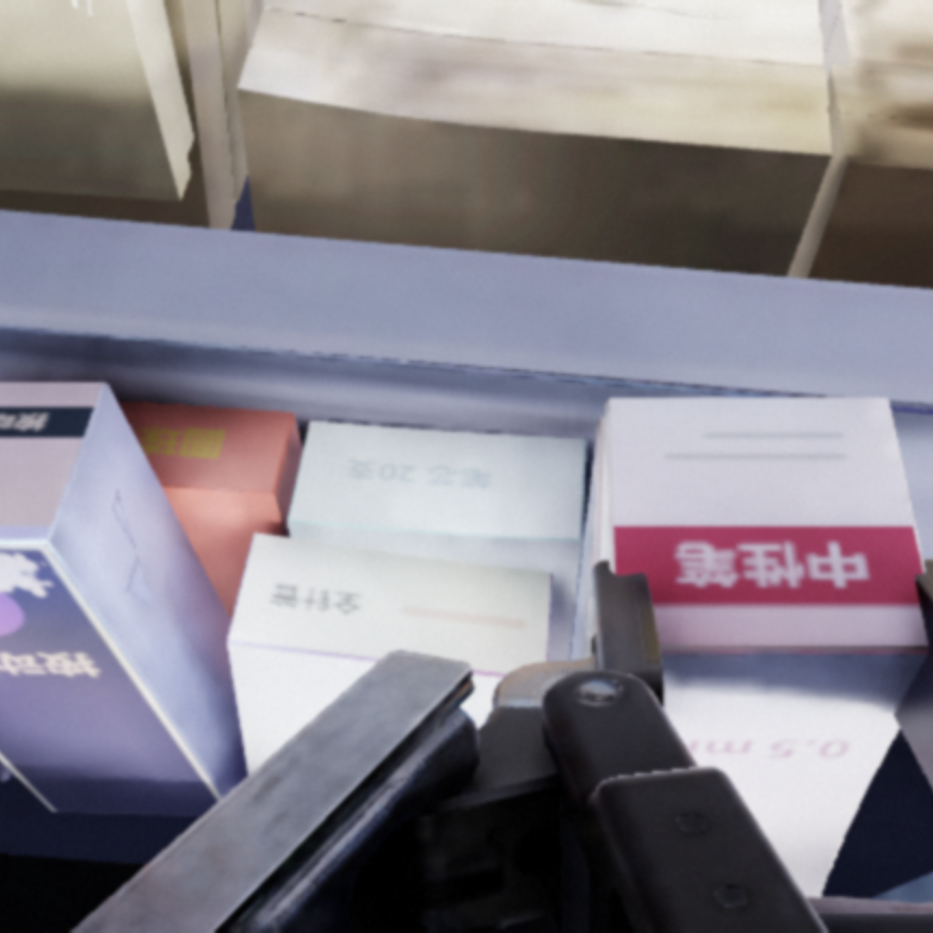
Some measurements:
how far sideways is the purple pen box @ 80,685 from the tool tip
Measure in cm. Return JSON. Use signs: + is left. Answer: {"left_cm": 13.3}
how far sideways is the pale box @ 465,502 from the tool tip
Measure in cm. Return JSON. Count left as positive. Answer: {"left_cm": 5.0}
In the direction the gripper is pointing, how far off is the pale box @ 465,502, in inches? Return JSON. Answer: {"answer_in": 3.9}
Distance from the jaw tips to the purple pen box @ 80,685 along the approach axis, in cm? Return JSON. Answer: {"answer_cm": 7.7}
